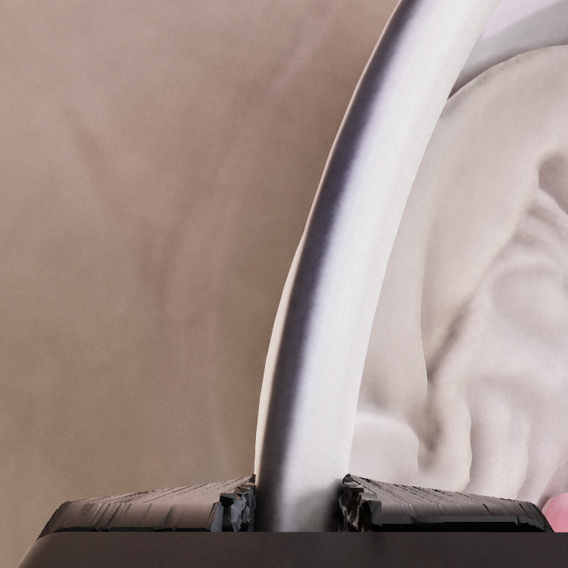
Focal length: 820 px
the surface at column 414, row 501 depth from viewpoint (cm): 10
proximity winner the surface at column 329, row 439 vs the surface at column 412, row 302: surface at column 329, row 439
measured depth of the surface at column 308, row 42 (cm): 28
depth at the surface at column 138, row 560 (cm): 8
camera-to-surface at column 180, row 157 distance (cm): 26
